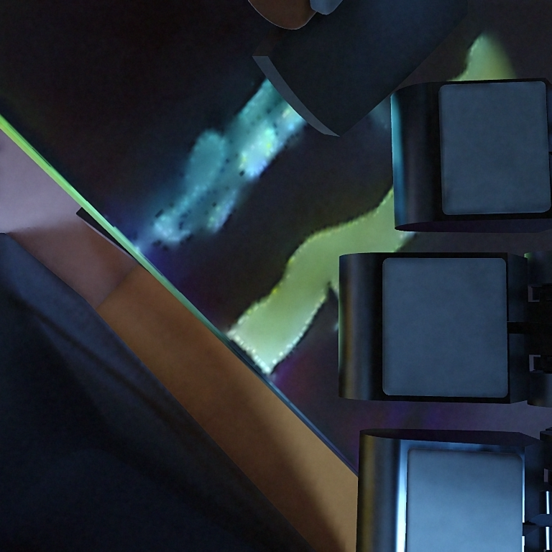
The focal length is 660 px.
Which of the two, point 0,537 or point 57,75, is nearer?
point 57,75

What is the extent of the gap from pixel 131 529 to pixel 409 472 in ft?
0.68

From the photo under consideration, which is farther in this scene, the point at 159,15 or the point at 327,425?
the point at 327,425

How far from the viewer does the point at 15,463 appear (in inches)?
10.77

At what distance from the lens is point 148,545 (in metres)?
0.30

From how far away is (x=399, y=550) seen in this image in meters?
0.12

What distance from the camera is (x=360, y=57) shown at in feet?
0.43

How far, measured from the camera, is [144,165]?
0.15 metres

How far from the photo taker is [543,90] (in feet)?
0.43

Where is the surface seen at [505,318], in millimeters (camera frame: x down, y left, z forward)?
(8, -43, 123)

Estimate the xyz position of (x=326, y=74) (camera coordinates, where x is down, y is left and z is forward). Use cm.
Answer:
(-4.0, -1.0, 13.1)

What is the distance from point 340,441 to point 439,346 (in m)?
0.10

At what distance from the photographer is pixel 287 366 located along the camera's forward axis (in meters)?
0.20

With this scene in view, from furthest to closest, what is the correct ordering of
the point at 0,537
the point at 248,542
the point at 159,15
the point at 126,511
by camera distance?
the point at 248,542 > the point at 126,511 > the point at 0,537 > the point at 159,15

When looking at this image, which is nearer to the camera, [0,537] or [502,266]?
[502,266]

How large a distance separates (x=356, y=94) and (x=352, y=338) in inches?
1.96

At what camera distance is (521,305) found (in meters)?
0.13

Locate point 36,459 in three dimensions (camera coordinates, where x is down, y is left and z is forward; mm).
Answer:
(75, 98, 271)

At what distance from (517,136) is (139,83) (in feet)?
0.27

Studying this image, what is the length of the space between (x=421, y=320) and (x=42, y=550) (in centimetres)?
21.5

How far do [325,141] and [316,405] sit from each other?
8.2 centimetres

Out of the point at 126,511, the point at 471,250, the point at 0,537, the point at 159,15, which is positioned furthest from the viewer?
the point at 126,511

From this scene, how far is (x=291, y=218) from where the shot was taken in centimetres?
18.2
